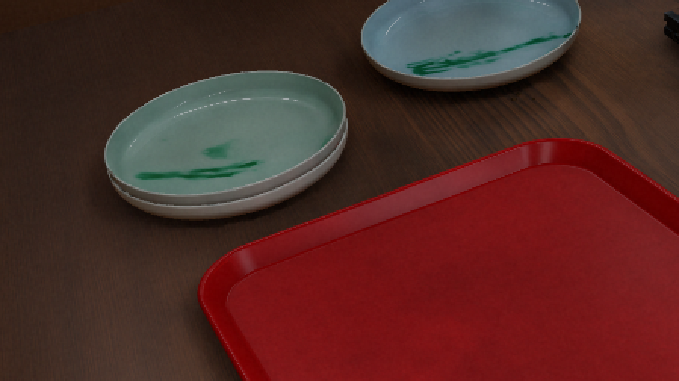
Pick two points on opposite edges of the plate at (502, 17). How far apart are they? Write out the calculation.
True size ≈ 18.4 cm
Opposite edges: (360, 37), (578, 27)
Apparent size = sqrt((578 - 360)^2 + (37 - 27)^2) = 218 px
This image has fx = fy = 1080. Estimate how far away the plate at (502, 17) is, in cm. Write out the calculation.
Depth = focal length * true size / apparent size = 1080 * 18.4 / 218 = 91.2 cm
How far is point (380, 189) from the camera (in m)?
0.776
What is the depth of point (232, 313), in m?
0.673
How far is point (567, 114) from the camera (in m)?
0.827
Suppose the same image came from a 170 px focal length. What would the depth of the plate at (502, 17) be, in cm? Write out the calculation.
Depth = focal length * true size / apparent size = 170 * 18.4 / 218 = 14.3 cm
